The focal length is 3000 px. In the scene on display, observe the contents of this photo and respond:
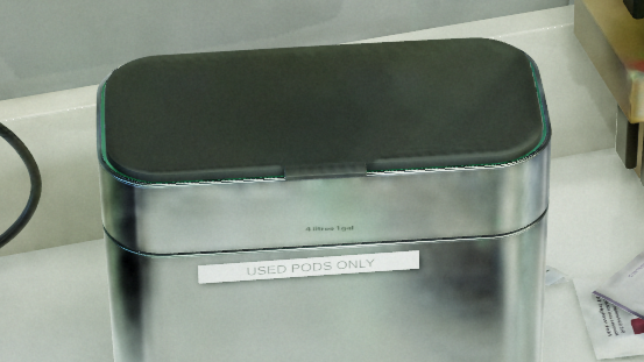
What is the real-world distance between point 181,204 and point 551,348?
312 millimetres

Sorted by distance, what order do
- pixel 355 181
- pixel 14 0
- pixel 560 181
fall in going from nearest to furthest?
pixel 355 181, pixel 14 0, pixel 560 181

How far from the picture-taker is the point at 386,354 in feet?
5.461

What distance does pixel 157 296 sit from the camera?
1.630 meters

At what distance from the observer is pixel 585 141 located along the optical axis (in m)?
1.954

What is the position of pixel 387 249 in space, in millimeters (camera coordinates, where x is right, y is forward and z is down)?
(35, 1619, 37)

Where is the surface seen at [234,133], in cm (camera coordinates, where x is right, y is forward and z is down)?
(-4.7, 161.2, -2.6)

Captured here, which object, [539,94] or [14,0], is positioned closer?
[539,94]

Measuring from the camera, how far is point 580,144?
1955mm

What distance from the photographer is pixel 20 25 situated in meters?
1.811

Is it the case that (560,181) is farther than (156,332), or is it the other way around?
(560,181)

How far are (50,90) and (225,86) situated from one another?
0.228 metres

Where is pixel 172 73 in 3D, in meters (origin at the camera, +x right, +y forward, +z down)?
(-0.082, 1.658, -0.059)

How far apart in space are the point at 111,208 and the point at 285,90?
11.8 cm

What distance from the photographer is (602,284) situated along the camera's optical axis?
183.4 centimetres

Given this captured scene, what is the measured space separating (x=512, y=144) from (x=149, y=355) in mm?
236

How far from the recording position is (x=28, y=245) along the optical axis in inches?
74.15

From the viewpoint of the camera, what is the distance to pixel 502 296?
5.400 ft

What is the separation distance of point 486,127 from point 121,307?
8.83 inches

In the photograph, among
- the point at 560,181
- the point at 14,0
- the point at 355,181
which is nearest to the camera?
the point at 355,181

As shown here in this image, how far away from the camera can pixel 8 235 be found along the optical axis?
1762 mm

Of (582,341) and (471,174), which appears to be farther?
(582,341)

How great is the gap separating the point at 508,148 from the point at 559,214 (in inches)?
12.51
